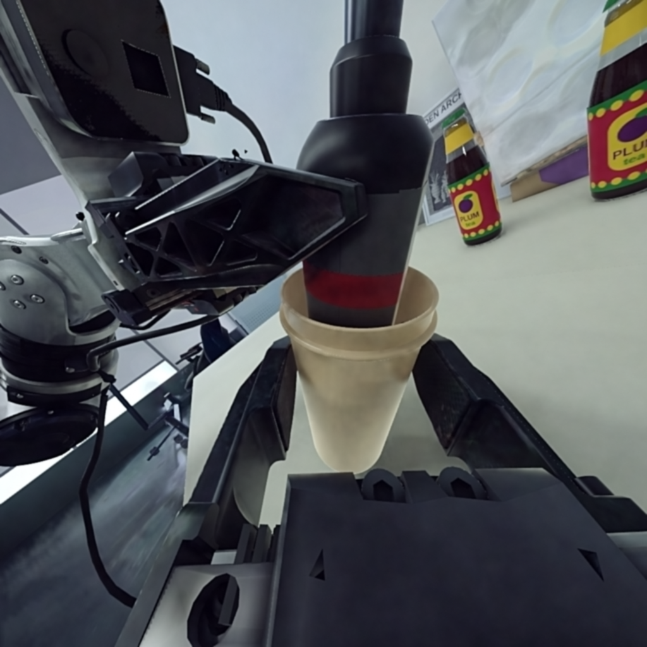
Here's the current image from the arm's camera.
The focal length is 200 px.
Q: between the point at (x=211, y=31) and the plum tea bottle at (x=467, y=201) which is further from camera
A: The point at (x=211, y=31).
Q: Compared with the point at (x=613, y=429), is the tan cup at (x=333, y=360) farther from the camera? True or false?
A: False.
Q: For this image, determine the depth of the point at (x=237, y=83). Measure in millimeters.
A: 825 mm.
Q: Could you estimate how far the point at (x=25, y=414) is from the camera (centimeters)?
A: 16.3 cm.
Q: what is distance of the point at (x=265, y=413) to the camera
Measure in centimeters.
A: 5.6 cm.
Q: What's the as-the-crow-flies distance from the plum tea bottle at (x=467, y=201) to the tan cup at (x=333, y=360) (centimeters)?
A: 36.7 cm.
